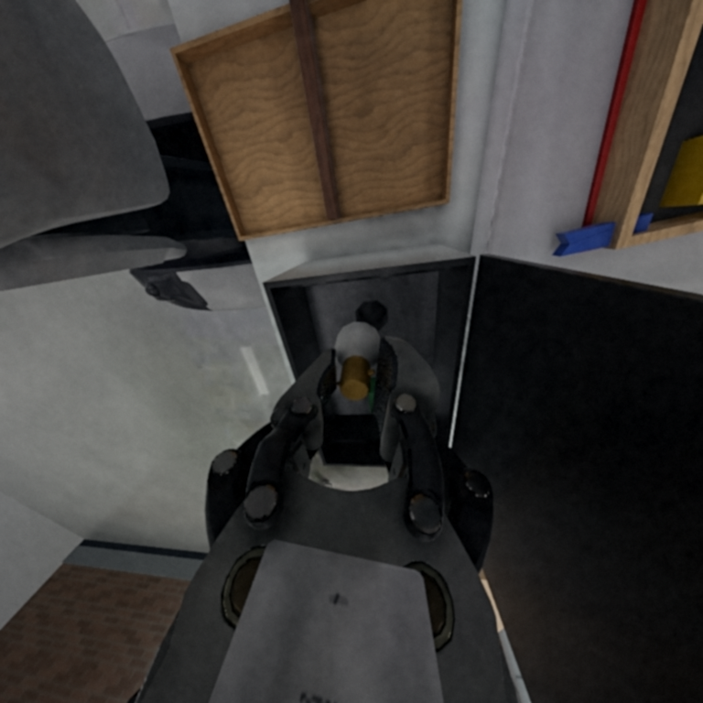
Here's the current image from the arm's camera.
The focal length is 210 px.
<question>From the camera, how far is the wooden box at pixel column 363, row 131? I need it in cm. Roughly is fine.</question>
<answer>16 cm</answer>
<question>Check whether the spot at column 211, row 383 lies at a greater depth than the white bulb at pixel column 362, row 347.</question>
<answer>yep</answer>
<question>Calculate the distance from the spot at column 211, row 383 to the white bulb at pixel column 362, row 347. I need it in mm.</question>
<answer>1594 mm</answer>
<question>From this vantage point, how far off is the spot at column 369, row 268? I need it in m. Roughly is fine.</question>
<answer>0.13 m</answer>
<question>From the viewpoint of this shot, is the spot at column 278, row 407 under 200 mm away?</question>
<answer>yep</answer>
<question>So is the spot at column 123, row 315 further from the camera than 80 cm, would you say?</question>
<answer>yep</answer>
